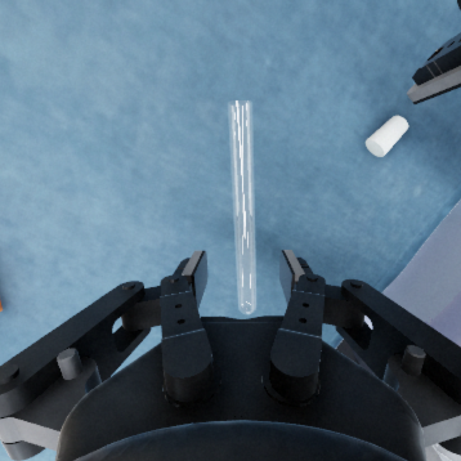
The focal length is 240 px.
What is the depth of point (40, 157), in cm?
21.2
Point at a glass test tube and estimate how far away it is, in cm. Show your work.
Pixel: (247, 274)
Edge pixels: (239, 100), (250, 314)
Size in pixels = √((250 - 239)² + (314 - 100)²) = 214 px
Real size ≈ 19.0 cm
Distance = focal length × real size / size in pixels = 240 × 19.0 / 214 = 21.3 cm
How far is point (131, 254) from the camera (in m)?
0.245
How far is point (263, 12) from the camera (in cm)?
17.8
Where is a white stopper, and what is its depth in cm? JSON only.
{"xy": [395, 128], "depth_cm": 19.1}
